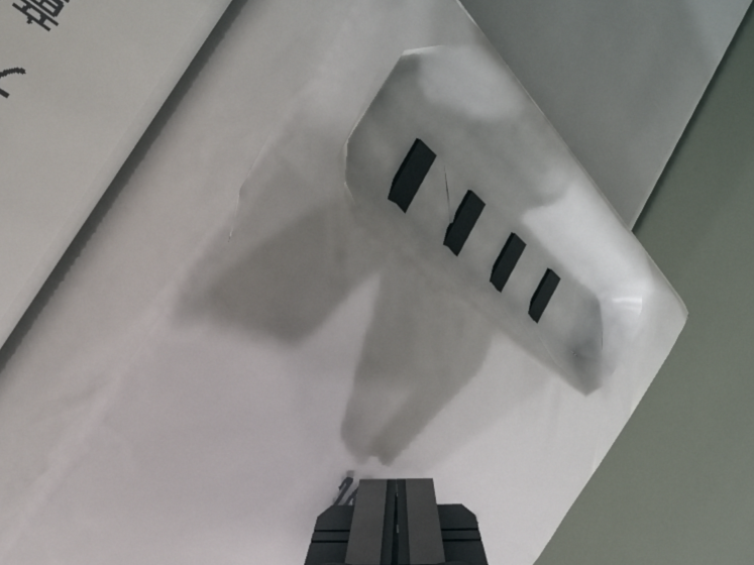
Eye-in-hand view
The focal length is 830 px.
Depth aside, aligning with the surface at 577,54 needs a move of 4 centimeters right and 9 centimeters up.
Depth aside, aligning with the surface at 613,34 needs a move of 5 centimeters right and 10 centimeters up.
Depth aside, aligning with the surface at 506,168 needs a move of 2 centimeters right and 7 centimeters up.
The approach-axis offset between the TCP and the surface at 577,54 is 6 centimeters.
